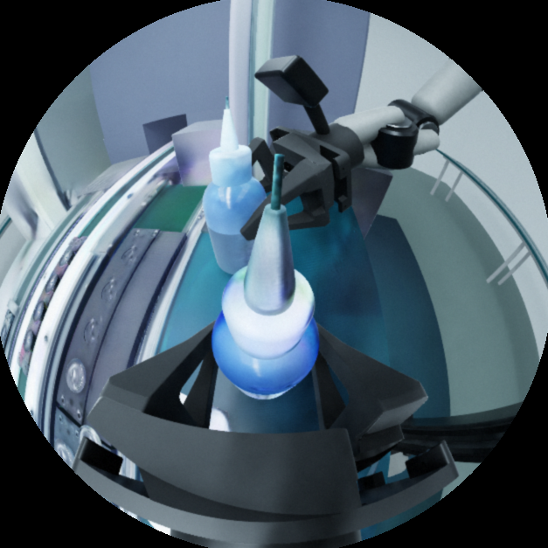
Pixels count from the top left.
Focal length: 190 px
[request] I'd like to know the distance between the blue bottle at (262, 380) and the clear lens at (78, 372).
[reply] 206 mm.
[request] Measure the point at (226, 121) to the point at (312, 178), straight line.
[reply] 73 mm.
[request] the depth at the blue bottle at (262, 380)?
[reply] 71 mm.
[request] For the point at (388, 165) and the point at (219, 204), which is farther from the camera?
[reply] The point at (388, 165).
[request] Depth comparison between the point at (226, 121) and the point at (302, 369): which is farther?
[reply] The point at (226, 121).
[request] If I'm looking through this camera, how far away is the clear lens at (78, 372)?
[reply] 104 mm.
